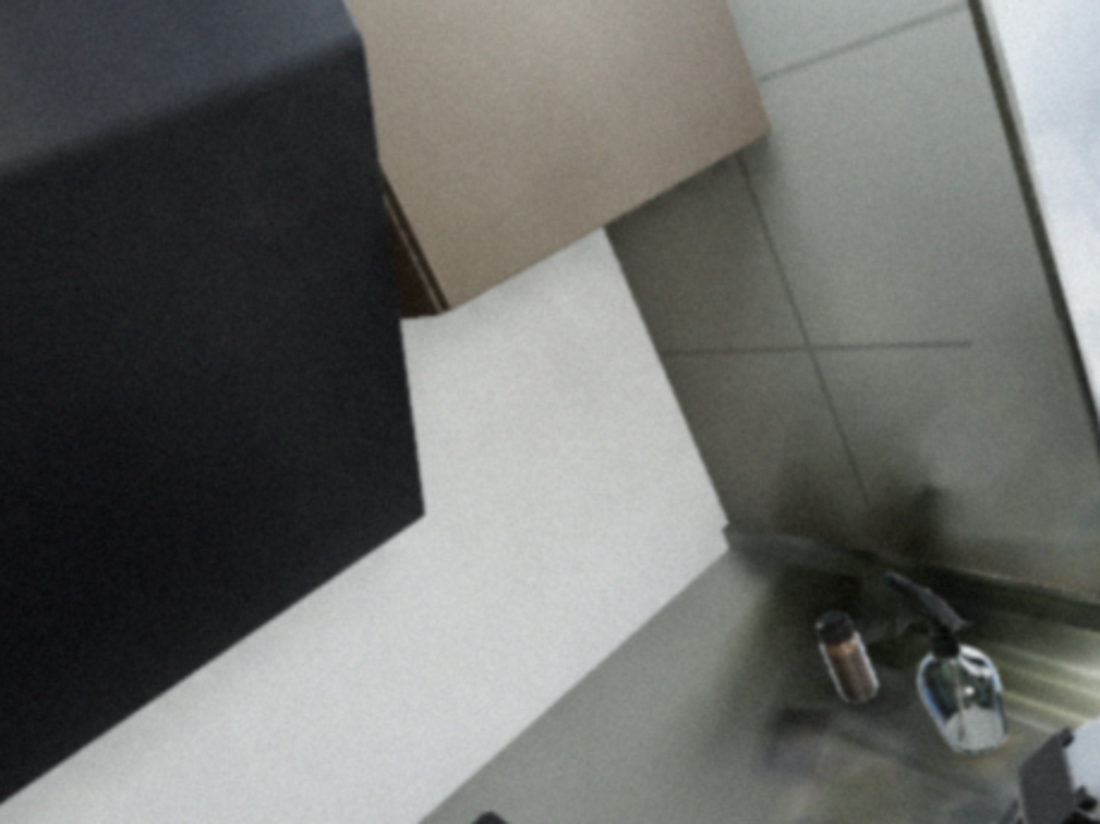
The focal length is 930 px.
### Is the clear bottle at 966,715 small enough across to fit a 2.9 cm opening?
no

